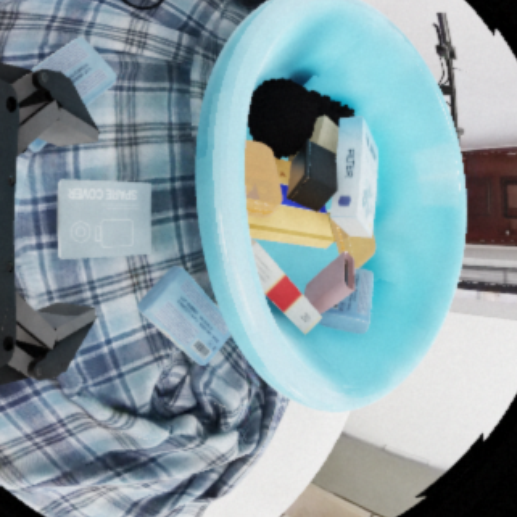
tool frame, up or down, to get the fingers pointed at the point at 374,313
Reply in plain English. In the gripper's frame, the vertical direction toward the point at 374,313 is down.
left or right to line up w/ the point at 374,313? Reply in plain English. To line up with the point at 374,313, the gripper must shift right.
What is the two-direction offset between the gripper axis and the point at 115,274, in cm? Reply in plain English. The alignment correction needed for the point at 115,274 in the gripper's own frame is 0.1 cm right and 3.4 cm down.
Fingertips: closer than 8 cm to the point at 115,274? Yes
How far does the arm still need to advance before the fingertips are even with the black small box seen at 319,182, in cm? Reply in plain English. Projected onto the approach axis, the distance from the fingertips to the black small box seen at 319,182 comes to 5.1 cm.
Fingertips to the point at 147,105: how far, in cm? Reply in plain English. From the end effector fingertips to the point at 147,105 it is 10.5 cm.
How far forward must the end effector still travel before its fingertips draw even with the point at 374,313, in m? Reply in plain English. Measured along the approach axis, the fingertips are short of the point at 374,313 by 0.123 m.
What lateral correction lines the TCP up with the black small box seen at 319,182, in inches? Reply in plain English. The lateral move that lines the hand up with the black small box seen at 319,182 is 5.6 in right.
